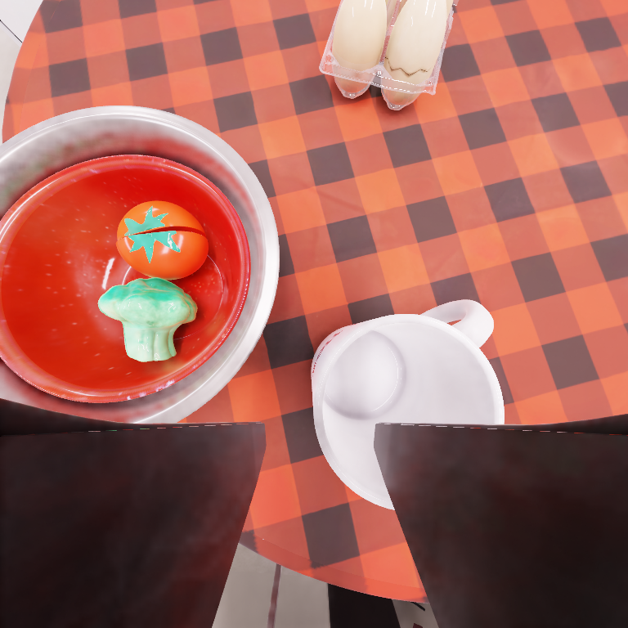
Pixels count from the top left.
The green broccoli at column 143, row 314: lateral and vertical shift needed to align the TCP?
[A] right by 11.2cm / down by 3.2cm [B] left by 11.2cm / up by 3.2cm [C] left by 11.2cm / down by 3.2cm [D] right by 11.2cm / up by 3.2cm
[B] left by 11.2cm / up by 3.2cm

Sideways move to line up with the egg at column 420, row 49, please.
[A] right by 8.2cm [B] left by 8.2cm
[A] right by 8.2cm

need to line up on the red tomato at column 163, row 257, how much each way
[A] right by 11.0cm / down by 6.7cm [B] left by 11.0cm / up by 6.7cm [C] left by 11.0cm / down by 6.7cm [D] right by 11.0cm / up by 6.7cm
[B] left by 11.0cm / up by 6.7cm

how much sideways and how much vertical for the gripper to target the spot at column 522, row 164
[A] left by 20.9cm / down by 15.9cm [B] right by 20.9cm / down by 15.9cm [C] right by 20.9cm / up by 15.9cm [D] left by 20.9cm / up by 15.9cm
[C] right by 20.9cm / up by 15.9cm

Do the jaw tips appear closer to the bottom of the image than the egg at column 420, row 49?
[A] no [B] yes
[B] yes

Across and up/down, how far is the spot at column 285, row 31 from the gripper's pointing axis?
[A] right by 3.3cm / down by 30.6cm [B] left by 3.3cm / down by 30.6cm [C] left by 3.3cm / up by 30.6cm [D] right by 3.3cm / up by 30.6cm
[C] left by 3.3cm / up by 30.6cm

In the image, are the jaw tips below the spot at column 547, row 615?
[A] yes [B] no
[B] no

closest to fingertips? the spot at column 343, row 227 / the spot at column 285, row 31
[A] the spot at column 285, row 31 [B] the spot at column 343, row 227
[B] the spot at column 343, row 227

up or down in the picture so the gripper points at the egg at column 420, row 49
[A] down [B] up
[B] up

